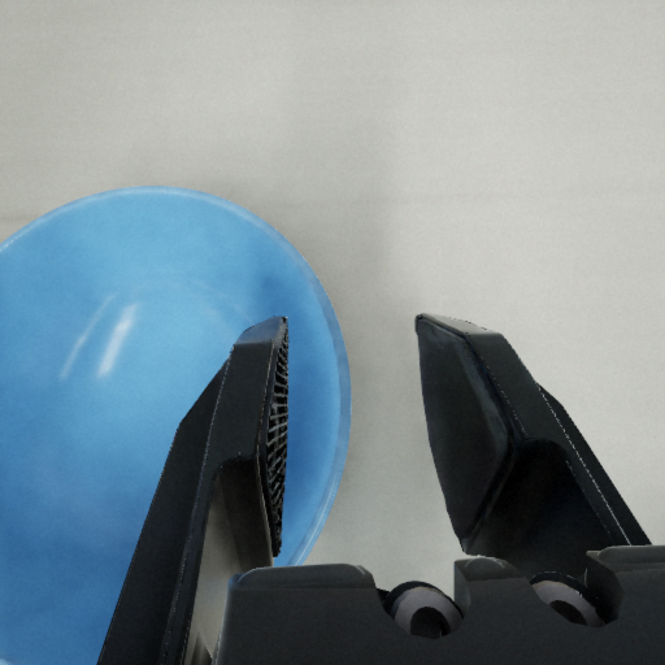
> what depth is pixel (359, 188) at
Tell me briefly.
Looks like 184 millimeters.
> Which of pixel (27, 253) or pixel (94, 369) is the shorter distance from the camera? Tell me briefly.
Pixel (27, 253) is nearer.
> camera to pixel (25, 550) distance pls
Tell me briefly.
The camera is 132 millimeters from pixel (25, 550).
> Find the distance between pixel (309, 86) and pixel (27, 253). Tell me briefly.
142 millimeters or so.
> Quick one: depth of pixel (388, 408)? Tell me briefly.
160 millimeters or so.
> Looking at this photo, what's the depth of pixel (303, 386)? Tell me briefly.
151 millimeters, roughly.
